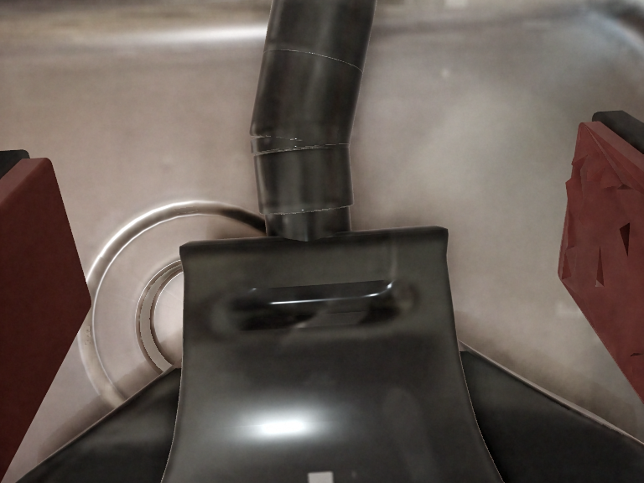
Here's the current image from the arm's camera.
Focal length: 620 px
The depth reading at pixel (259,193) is 23.4 centimeters.
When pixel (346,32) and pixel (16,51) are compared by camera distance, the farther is pixel (16,51).
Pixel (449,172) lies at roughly 26.9 centimeters from the camera.
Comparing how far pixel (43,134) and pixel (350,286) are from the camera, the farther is pixel (43,134).
